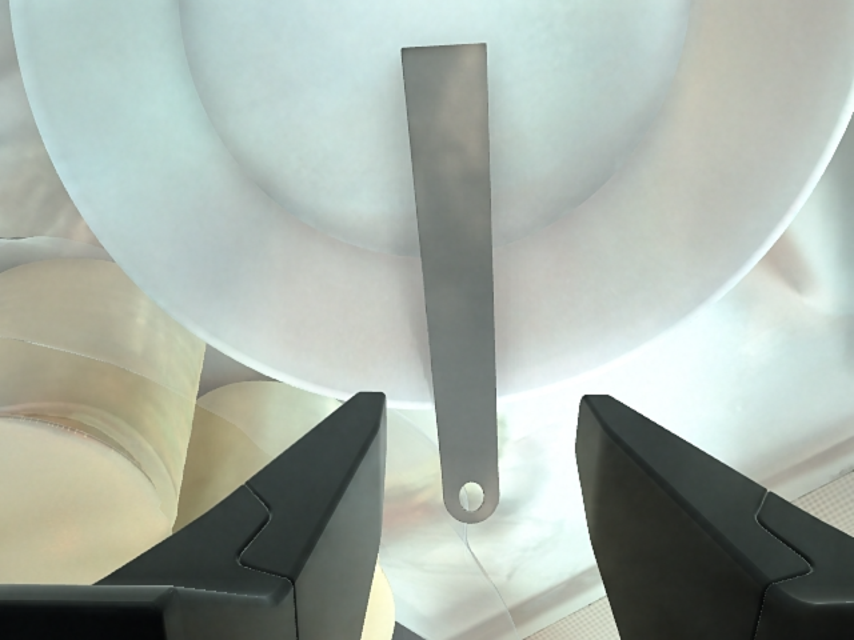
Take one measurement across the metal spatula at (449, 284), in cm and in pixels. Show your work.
Real span ≈ 1.5 cm
Edges: (423, 286), (493, 282)
Apparent span = √((493 − 423)² + (286 − 282)²) = 70 px
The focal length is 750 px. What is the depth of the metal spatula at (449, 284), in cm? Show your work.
Distance = focal length × real span / apparent span = 750 × 1.5 / 70 = 16.1 cm
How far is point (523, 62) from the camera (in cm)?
16.5
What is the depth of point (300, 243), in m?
0.177
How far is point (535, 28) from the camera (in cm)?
16.2
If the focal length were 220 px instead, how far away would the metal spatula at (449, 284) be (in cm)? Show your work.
Distance = focal length × real span / apparent span = 220 × 1.5 / 70 = 4.7 cm
